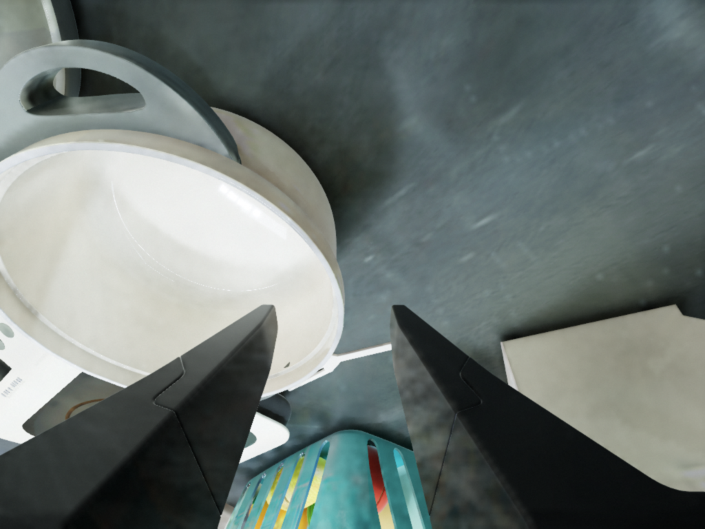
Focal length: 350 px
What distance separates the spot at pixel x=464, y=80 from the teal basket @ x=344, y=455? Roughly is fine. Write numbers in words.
twenty-six centimetres

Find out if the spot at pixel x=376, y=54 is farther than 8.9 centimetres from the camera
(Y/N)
Y

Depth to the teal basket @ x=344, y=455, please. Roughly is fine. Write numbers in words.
twenty-seven centimetres

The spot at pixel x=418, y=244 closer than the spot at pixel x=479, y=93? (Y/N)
N

